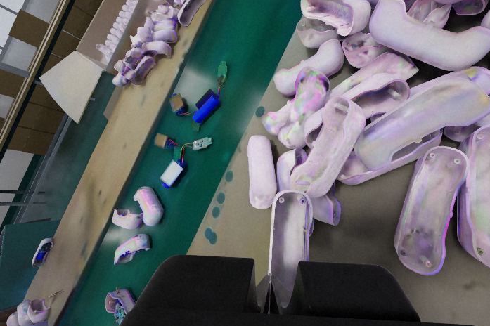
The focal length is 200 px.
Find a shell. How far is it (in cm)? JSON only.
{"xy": [439, 177], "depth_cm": 17.0}
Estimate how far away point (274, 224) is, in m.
0.16
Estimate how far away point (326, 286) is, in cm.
3.8
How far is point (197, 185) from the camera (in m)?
0.35
